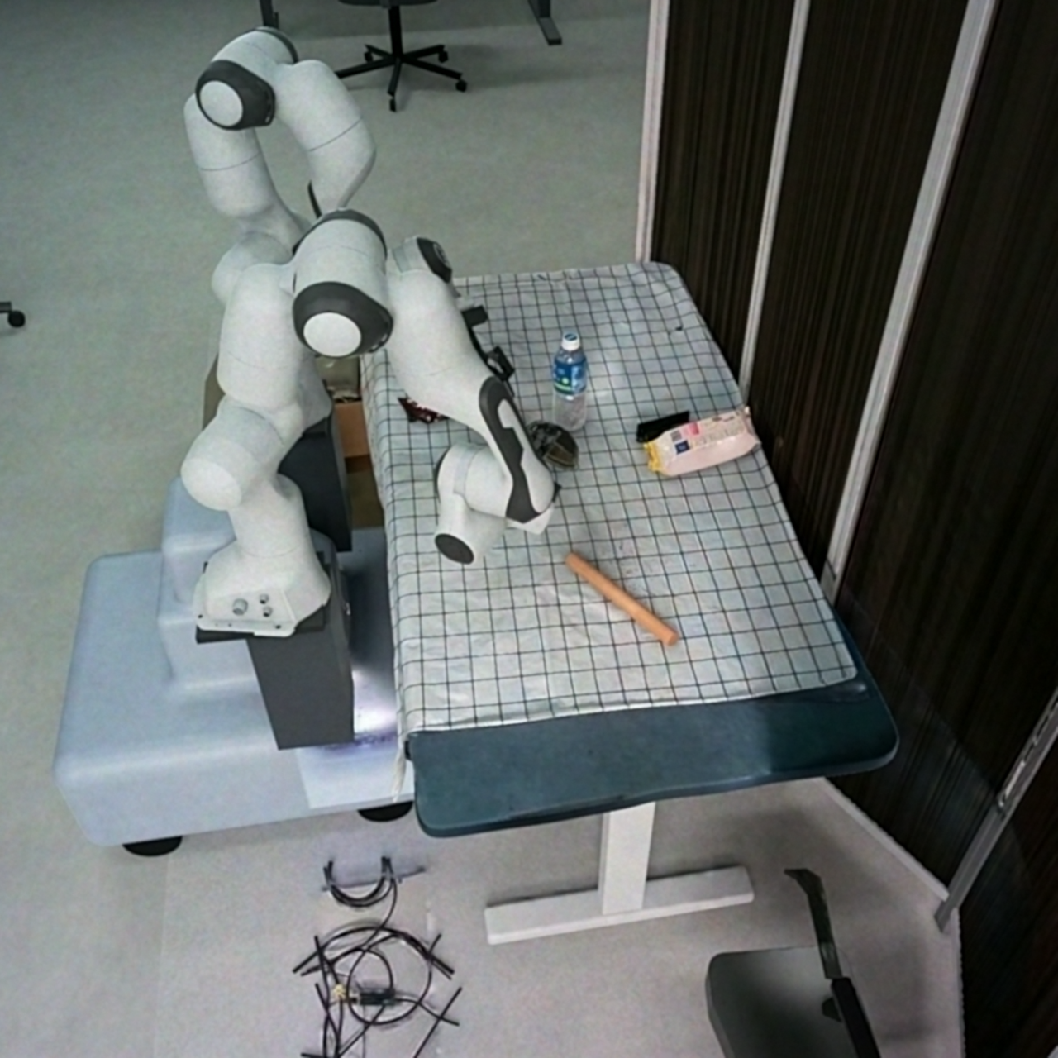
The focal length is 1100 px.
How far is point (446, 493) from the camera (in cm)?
163.4
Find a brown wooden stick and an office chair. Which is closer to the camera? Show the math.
Brown wooden stick: pixel (669, 636), depth ~ 172.7 cm
Office chair: pixel (830, 1015), depth ~ 152.7 cm
Compare the depths: 152.7 < 172.7
Answer: office chair
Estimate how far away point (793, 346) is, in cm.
204.2
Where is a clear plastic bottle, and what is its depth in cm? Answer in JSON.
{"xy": [564, 402], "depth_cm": 208.4}
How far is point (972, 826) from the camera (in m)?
1.970
